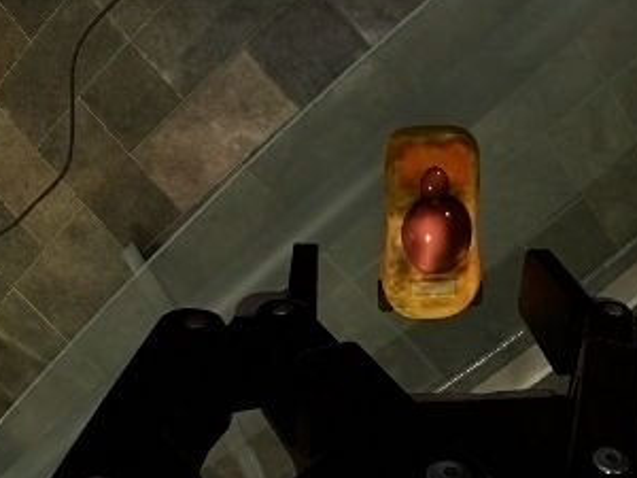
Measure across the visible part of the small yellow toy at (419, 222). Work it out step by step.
Actual size ≈ 3.4 cm
Endpoints: (386, 222), (477, 222)
Apparent size = 477 - 386 = 91 px
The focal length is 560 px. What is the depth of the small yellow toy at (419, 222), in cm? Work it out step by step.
Distance = focal length · actual size / apparent size = 560 · 3.4 / 91 = 20.9 cm
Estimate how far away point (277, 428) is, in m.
0.114
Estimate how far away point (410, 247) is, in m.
0.198
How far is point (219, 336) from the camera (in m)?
0.110
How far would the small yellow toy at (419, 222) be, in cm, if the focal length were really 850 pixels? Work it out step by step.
Distance = focal length · actual size / apparent size = 850 · 3.4 / 91 = 31.8 cm
